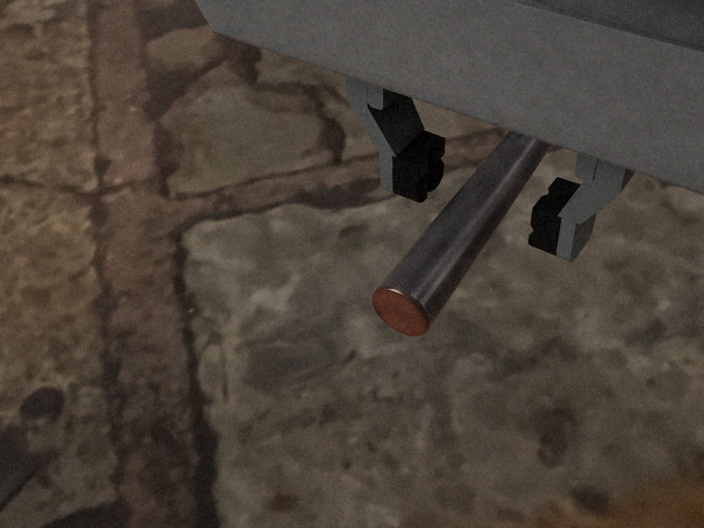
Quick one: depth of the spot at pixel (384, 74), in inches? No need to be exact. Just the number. 10
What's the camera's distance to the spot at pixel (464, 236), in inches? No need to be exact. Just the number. 11
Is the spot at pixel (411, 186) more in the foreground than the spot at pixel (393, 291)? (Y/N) N.
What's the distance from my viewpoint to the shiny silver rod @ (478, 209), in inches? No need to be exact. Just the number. 11
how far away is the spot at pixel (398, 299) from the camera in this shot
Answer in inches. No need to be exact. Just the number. 10
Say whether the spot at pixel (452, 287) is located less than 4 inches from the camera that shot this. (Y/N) N.
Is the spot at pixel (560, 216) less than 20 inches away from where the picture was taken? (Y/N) Y.
